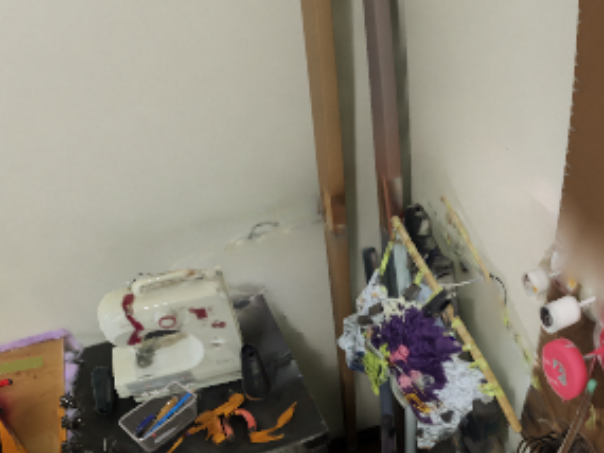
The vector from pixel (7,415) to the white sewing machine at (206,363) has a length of 0.48m.
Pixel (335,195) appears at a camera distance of 1.38m.
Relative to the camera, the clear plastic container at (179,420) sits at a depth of 1.22m.
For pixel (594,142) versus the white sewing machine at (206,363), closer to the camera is pixel (594,142).
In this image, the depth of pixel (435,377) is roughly 1.22m.
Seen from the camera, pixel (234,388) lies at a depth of 1.32m.
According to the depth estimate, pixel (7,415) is 1.27m from the camera.
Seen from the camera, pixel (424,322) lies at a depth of 1.21m.
